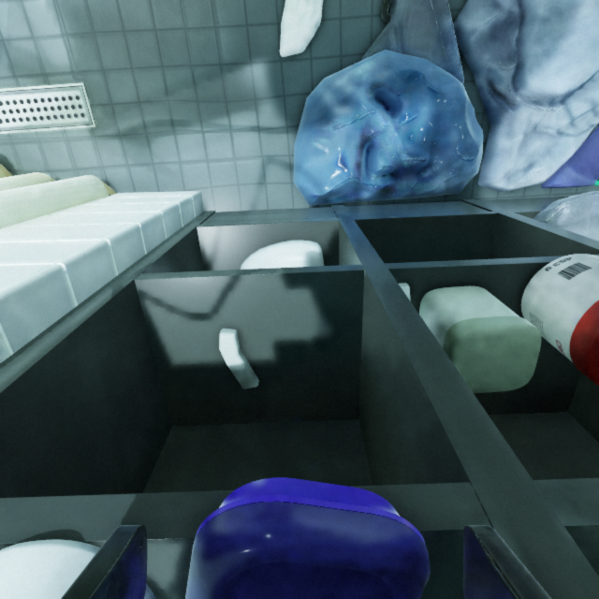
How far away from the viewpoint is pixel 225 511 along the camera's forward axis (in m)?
0.092

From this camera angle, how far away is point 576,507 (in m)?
0.121

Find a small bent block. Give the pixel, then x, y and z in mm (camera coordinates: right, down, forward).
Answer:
[235, 357], at (-69, 62, 370)

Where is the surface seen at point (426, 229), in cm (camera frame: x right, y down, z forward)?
(20.7, -11.4, 56.5)

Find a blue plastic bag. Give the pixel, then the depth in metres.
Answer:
(426, 155), 0.562 metres

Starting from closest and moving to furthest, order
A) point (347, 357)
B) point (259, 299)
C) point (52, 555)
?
1. point (52, 555)
2. point (259, 299)
3. point (347, 357)

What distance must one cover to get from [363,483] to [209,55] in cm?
67.4

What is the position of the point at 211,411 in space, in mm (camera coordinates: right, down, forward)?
(-107, 136, 420)

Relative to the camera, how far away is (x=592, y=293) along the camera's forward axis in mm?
281

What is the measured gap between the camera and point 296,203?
68.3cm

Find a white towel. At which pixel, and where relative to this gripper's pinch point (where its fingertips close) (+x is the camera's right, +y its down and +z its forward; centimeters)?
(301, 25), offset (0.2, -50.7, 44.9)

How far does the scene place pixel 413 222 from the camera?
1.836 ft

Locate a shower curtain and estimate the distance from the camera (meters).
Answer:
(21, 197), 0.448 meters

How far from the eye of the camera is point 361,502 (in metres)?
0.099

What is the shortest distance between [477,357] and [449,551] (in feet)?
0.626

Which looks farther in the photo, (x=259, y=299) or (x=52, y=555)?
(x=259, y=299)

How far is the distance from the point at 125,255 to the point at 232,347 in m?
0.156

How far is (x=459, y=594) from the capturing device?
0.133 metres

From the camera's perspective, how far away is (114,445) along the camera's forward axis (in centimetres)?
30.2

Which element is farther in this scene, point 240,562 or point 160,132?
point 160,132

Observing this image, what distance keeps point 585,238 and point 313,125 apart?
407 mm
